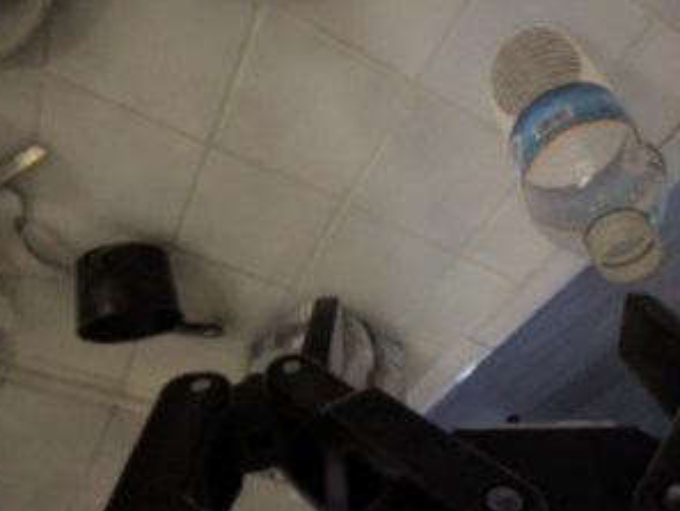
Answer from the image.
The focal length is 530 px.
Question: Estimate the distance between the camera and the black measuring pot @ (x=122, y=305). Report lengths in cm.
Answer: 40.4 cm

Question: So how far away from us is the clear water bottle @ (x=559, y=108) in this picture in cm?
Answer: 24.2 cm

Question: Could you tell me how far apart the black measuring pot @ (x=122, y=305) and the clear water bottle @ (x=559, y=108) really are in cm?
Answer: 32.5 cm

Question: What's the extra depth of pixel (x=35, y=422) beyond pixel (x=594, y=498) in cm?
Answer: 49.5 cm

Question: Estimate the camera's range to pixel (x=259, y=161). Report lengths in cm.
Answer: 41.0 cm

